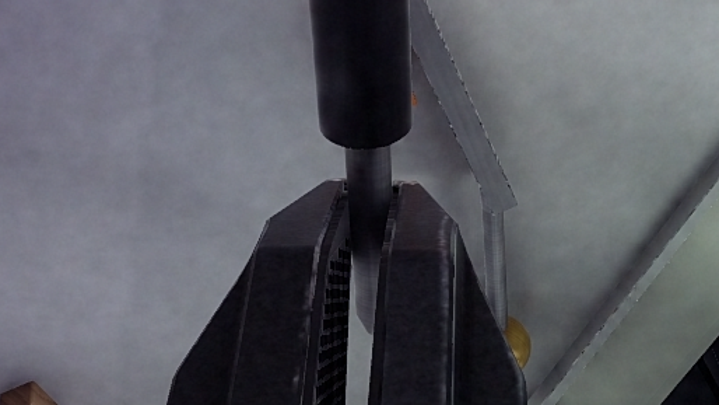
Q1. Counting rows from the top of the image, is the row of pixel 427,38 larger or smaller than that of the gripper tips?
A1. Smaller.

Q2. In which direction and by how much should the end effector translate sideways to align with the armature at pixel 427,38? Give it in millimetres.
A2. 6 mm right.

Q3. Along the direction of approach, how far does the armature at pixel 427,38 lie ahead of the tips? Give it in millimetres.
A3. 63 mm.

